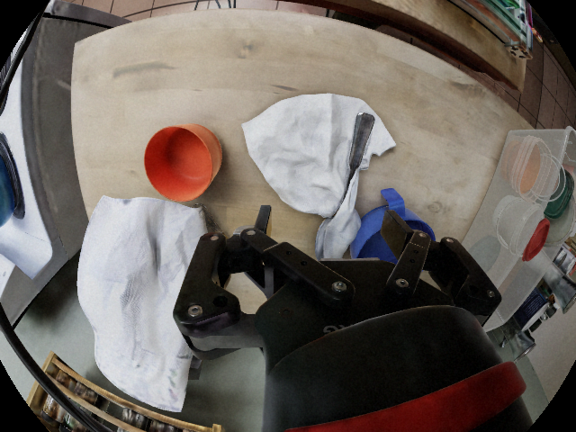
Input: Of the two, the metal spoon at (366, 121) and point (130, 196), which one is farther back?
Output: point (130, 196)
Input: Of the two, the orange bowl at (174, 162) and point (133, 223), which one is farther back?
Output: the orange bowl at (174, 162)
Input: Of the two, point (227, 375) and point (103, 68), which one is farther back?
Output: point (227, 375)
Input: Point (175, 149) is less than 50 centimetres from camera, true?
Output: yes
